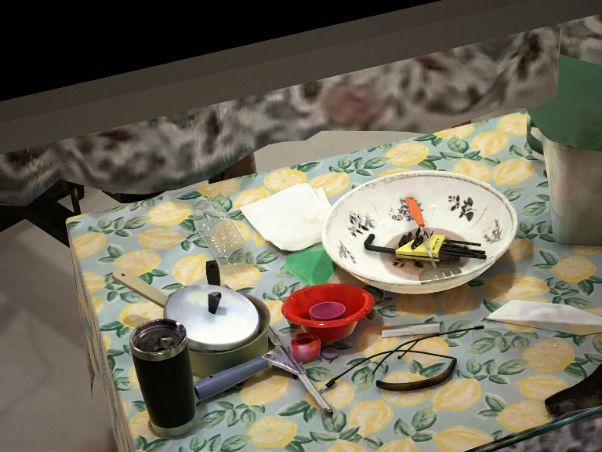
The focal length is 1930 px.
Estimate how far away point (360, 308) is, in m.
3.147
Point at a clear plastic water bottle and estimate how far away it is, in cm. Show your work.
Location: (212, 235)
Edges: (206, 244), (235, 226)
Apparent span = √((235 − 206)² + (244 − 226)²) = 34 px
True span ≈ 6.0 cm
Depth = focal length × true span / apparent span = 1930 × 6.0 / 34 = 340.6 cm
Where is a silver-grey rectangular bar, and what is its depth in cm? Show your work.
Location: (386, 331)
Edges: (381, 332), (439, 327)
Apparent span = √((439 − 381)² + (332 − 327)²) = 58 px
True span ≈ 9.4 cm
Depth = focal length × true span / apparent span = 1930 × 9.4 / 58 = 312.8 cm
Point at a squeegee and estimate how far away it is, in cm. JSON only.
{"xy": [252, 366], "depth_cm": 305.8}
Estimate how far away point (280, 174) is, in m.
3.565
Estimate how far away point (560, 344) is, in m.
3.077
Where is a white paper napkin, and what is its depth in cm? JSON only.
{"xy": [291, 228], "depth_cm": 339.8}
